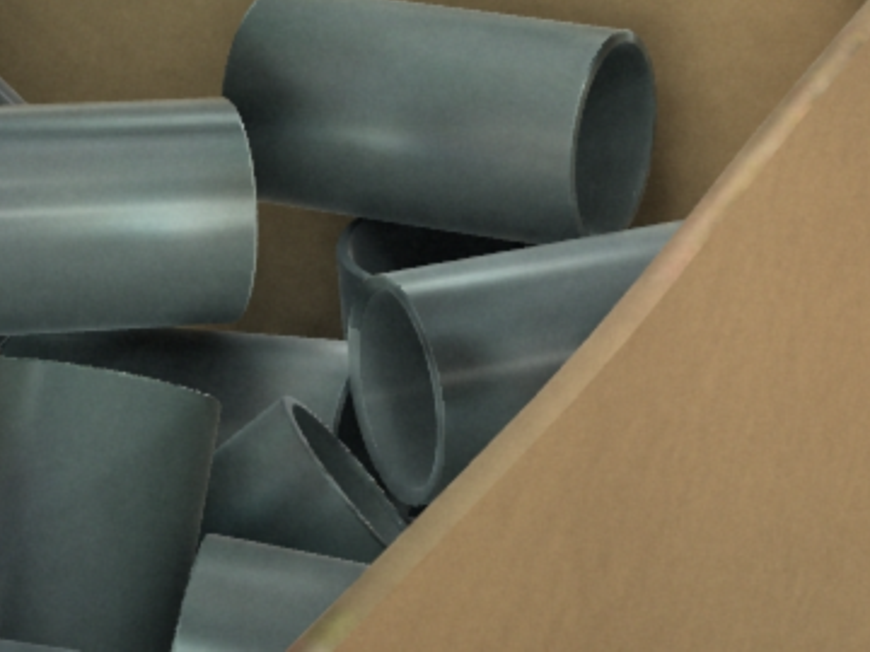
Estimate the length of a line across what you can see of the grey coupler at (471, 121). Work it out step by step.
Actual span ≈ 5.5 cm
Endpoints: (222, 89), (654, 146)
Span in pixels = √((654 - 222)² + (146 - 89)²) = 436 px
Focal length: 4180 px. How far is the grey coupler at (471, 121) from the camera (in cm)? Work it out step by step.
Depth = focal length × actual span / span in pixels = 4180 × 5.5 / 436 = 52.7 cm
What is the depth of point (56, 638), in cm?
45.0
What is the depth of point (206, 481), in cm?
46.6
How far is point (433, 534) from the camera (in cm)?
36.7
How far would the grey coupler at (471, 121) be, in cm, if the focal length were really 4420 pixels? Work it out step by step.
Depth = focal length × actual span / span in pixels = 4420 × 5.5 / 436 = 55.8 cm
